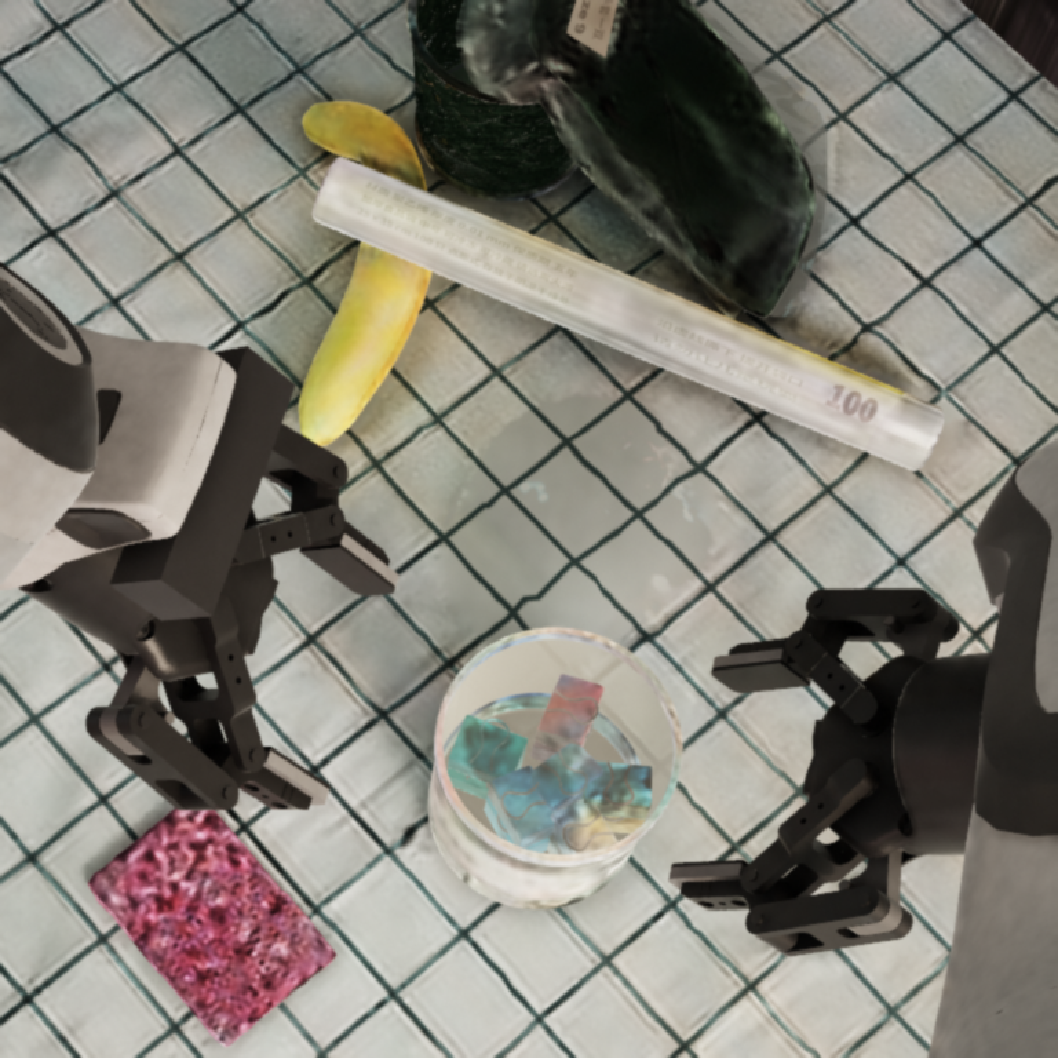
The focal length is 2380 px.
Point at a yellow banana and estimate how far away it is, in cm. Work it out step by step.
Pixel: (327, 412)
Edges: (325, 337), (393, 365)
Apparent size = √((393 - 325)² + (365 - 337)²) = 74 px
Actual size ≈ 3.4 cm
Depth = focal length · actual size / apparent size = 2380 · 3.4 / 74 = 109.4 cm
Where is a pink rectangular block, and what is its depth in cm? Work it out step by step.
Pixel: (219, 955)
Edges: (141, 836), (281, 1002)
Apparent size = √((281 - 141)² + (1002 - 836)²) = 217 px
Actual size ≈ 9.3 cm
Depth = focal length · actual size / apparent size = 2380 · 9.3 / 217 = 102.0 cm
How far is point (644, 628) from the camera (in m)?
1.071
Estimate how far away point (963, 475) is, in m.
1.119
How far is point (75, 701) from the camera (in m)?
1.034
